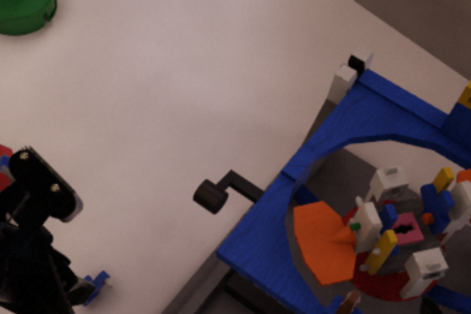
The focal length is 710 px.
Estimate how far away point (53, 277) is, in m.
0.57
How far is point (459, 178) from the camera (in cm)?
64.6
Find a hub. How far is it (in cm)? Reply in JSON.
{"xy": [343, 249], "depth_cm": 61.3}
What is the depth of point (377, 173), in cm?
63.7
